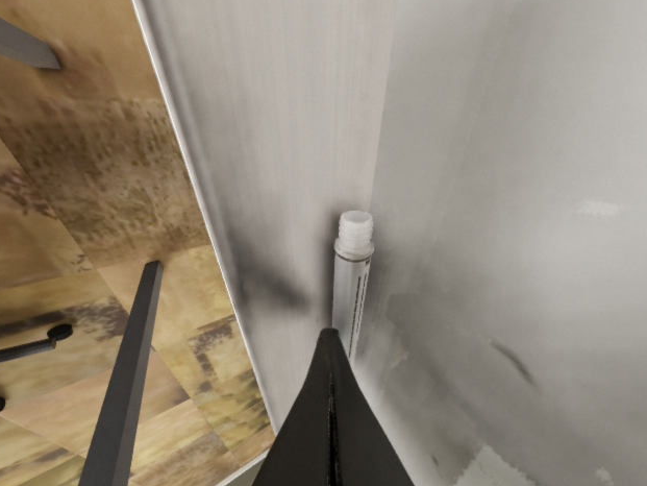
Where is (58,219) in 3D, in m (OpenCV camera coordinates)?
(-0.809, -0.069, 0.606)

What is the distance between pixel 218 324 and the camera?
107.3 centimetres

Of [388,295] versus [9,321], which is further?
[9,321]

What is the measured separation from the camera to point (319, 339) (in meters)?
0.084

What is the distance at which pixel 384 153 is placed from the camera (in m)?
0.065

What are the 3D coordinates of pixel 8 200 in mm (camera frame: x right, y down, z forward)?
(-863, -113, 544)

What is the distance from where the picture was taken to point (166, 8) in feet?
0.122

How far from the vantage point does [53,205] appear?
23.19 inches

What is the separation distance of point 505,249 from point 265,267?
6.8cm

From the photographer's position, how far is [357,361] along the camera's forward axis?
12.1 centimetres

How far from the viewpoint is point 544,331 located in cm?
4.1

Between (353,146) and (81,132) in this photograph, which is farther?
(81,132)

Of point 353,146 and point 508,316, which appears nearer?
point 508,316

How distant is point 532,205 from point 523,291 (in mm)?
18

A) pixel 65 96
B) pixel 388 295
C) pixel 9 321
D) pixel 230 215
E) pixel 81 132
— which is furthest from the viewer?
pixel 9 321

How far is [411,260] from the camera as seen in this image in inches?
2.63

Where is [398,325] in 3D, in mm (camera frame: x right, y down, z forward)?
(30, 33, 80)

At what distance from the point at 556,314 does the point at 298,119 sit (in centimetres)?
7.3

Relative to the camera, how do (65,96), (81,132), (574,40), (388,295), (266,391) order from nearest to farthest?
(574,40) < (388,295) < (266,391) < (65,96) < (81,132)

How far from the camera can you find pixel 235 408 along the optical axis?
1.490 m

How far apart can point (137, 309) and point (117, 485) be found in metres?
0.401

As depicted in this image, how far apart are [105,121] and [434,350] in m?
0.910
